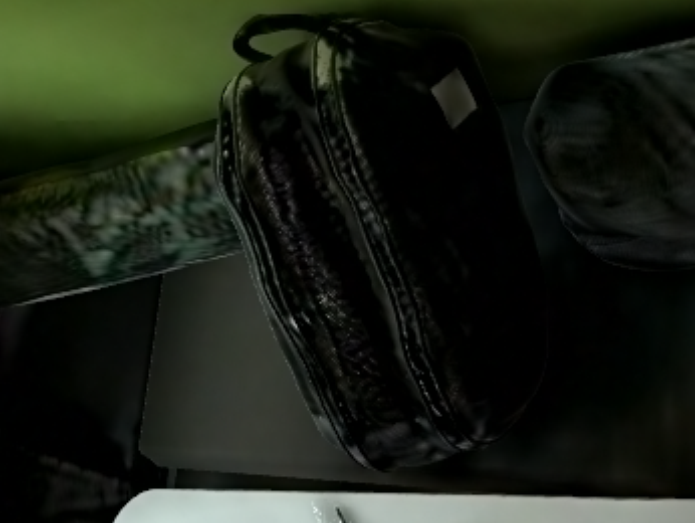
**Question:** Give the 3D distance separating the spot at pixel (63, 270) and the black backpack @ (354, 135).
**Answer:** Somewhere around 0.87m.

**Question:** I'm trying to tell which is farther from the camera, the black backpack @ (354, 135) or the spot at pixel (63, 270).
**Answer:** The spot at pixel (63, 270) lies farther out.

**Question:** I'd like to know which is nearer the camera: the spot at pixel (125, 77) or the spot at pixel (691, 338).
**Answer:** The closer one is the spot at pixel (691, 338).

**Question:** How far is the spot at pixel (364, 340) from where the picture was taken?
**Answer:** That's 1.54m.

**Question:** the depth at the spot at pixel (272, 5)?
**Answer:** Roughly 1.59m from the viewpoint.

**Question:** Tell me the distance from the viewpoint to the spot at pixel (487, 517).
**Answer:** It's roughly 1.41m from the lens.

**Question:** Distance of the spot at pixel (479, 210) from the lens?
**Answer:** Roughly 1.50m.

